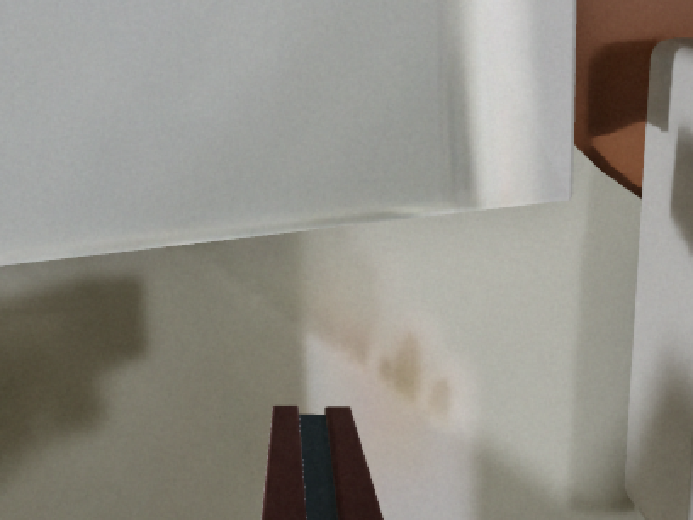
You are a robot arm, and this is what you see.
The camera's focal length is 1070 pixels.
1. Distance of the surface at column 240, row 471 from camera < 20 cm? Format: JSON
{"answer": false}
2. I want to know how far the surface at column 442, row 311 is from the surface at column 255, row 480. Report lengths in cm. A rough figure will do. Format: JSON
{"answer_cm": 6}
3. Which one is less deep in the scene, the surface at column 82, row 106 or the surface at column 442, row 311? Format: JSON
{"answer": "surface at column 82, row 106"}
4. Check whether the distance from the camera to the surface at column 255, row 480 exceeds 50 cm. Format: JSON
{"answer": false}
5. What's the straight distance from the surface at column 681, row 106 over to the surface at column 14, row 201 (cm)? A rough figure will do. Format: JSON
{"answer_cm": 15}
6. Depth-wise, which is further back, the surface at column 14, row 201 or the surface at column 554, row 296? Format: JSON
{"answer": "surface at column 554, row 296"}
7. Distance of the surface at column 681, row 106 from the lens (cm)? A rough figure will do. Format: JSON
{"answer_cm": 24}
